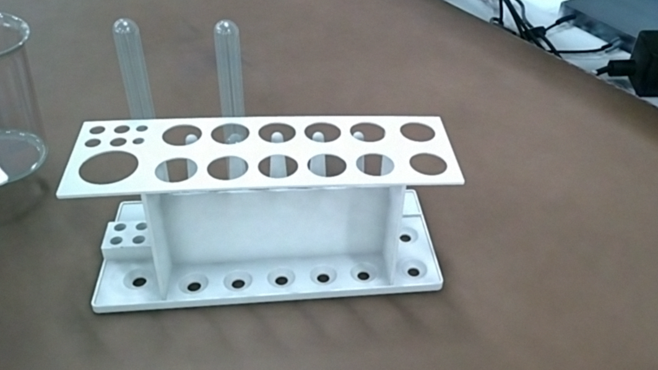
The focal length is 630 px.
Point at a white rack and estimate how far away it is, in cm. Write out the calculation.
Pixel: (348, 247)
Opposite edges: (255, 117), (267, 301)
Span in the image = sqrt((267 - 255)**2 + (301 - 117)**2) = 184 px
True span ~ 11.8 cm
Distance = focal length * true span / span in the image = 630 * 11.8 / 184 = 40.4 cm
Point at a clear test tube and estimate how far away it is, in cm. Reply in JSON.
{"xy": [129, 38], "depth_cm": 36.6}
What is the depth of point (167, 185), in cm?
34.2
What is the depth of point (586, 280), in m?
0.447
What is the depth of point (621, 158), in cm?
57.4
